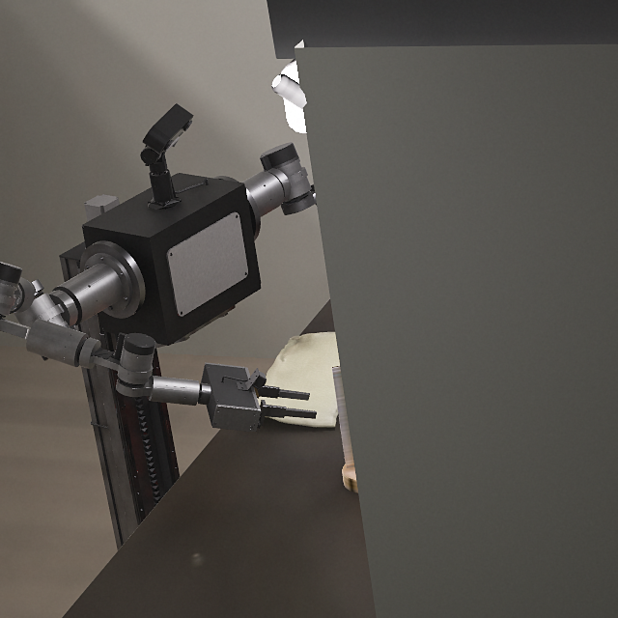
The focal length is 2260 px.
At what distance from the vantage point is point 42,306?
13.687 ft

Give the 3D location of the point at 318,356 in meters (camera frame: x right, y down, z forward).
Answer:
(0.018, 0.094, 4.449)

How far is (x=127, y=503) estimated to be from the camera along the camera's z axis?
476.8 centimetres

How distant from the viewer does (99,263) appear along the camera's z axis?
14.157 ft

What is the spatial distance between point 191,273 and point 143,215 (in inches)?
5.77

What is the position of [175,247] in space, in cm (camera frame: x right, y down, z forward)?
(-25.6, -11.8, 432.6)

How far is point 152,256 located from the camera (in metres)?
4.287

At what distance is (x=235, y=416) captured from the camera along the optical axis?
3.813 meters

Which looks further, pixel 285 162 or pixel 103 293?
pixel 285 162

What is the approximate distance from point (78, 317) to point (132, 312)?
126 millimetres

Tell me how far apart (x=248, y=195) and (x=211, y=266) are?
0.188 metres

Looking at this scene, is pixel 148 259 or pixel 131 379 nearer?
pixel 131 379

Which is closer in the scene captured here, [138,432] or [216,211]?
[216,211]

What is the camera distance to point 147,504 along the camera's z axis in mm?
4830

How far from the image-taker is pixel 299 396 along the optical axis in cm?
394.3

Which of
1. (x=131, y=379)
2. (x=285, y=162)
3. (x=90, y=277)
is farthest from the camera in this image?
(x=285, y=162)

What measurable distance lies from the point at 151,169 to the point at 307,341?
1.548 feet

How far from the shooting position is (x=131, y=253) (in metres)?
4.320

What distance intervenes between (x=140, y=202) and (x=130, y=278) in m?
0.220

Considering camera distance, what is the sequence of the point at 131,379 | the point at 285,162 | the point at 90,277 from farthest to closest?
the point at 285,162, the point at 90,277, the point at 131,379

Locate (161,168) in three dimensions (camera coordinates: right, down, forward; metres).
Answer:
(-0.286, -0.272, 4.376)

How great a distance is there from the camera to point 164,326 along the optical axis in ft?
14.262

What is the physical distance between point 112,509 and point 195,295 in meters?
0.682
